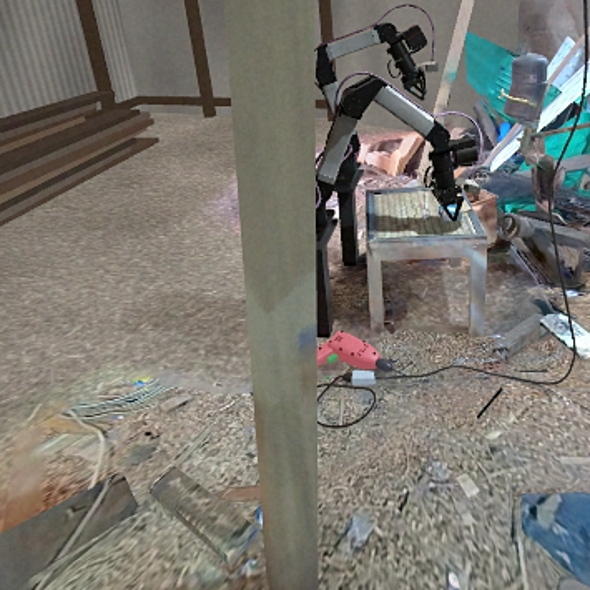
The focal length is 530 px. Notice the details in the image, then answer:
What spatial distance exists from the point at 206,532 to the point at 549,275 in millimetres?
1299

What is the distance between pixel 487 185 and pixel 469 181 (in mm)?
880

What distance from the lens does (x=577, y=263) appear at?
167.4 centimetres

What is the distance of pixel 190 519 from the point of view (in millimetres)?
1182

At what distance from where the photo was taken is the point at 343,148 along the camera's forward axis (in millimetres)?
1396

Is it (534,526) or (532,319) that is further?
(532,319)

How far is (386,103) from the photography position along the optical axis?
132.0 cm

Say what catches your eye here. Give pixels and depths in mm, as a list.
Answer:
- blue scrap [587, 527]: 1068 mm
- weathered plank [203, 507]: 1197 mm
- red power drill [361, 358]: 1527 mm

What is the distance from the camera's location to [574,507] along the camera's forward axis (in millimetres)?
1109

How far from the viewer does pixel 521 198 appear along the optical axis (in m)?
2.074

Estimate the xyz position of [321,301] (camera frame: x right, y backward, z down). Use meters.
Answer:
(0.084, -1.647, 0.013)

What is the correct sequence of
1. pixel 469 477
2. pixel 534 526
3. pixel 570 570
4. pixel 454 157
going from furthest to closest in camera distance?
pixel 454 157, pixel 469 477, pixel 534 526, pixel 570 570

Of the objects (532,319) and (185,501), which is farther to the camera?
(532,319)

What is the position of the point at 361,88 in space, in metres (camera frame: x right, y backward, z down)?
(0.165, -1.286, -0.524)

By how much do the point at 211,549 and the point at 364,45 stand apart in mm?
1432

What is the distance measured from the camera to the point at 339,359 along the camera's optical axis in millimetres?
1589

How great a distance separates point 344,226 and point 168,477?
1066 millimetres

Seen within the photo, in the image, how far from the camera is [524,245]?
1.774m
